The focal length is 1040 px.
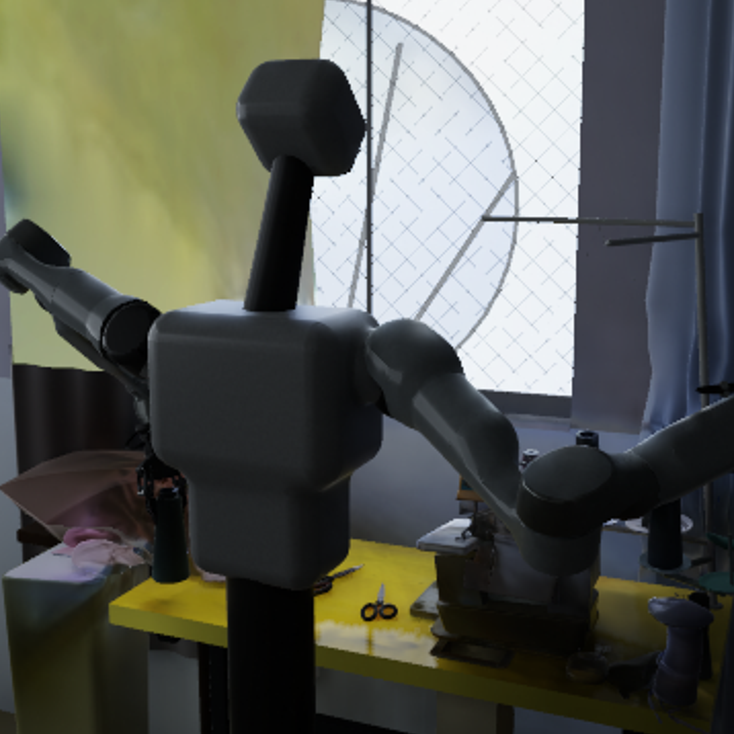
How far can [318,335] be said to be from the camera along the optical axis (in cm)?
134.5

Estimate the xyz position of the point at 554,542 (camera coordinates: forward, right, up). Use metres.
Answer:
(1.089, 0.195, -0.182)

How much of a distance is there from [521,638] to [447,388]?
2.342ft

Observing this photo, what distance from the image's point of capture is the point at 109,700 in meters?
2.203

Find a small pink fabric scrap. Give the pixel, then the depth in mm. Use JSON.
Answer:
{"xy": [91, 552], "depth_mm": 2192}

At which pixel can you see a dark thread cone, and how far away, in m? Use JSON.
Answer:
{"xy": [169, 562], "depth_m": 1.992}

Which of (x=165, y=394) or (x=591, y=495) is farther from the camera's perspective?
(x=165, y=394)

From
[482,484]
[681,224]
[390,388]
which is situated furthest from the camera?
[681,224]

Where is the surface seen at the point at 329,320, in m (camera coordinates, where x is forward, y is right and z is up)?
(1.379, -0.050, 0.061)

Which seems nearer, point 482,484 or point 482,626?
point 482,484

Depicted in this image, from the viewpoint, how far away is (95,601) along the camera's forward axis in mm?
2126

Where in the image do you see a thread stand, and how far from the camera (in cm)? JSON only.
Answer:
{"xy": [499, 218], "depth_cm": 205.4}

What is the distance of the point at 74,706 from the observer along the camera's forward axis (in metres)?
2.178

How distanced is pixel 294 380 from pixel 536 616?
713mm

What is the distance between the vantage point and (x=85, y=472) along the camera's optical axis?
2.476m

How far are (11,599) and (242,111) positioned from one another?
1.248 metres

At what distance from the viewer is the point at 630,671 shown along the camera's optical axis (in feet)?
5.636

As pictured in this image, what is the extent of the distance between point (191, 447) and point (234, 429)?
0.079m

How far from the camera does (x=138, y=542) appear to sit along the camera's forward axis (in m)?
2.284

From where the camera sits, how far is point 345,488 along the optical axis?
1505 millimetres
